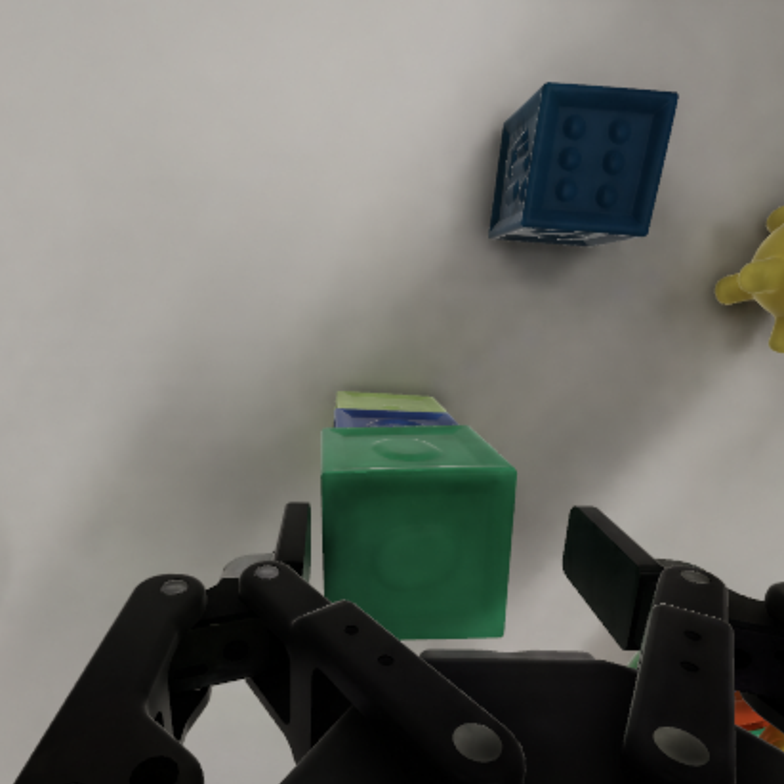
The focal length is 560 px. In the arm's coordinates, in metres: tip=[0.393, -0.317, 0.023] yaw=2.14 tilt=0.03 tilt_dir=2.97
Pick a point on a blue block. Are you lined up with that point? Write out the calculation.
Blue block: pixel (575, 191)
Where the gripper would land: (412, 477)
Gap right in the picture: about 0.071 m
Gap up in the picture: about 0.107 m
Picture right, in the arm's axes = (cos(yaw), sin(yaw)) = (cos(2.14), sin(2.14)) = (-0.539, 0.842)
Picture up, in the arm's axes = (-sin(yaw), cos(yaw)) = (-0.842, -0.539)
Move = gap right * picture right + gap up * picture up = 0.071 * (-0.539, 0.842) + 0.107 * (-0.842, -0.539) = (-0.128, 0.002) m
Goal = tip + move = (0.393, -0.317) + (-0.128, 0.002) = (0.265, -0.315) m
Length of the move = sqrt((-0.128)^2 + 0.002^2) = 0.128 m
Lined up (within 0.02 m)? 0.128 >= 0.02, so no
